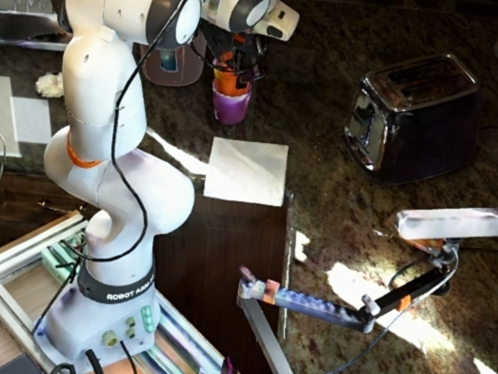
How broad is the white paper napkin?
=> Edge to edge, the white paper napkin spans 15 centimeters.
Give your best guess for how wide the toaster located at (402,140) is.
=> The toaster located at (402,140) is approximately 29 centimeters in width.
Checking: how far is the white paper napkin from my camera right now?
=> The scene depth at the white paper napkin is 210 centimeters.
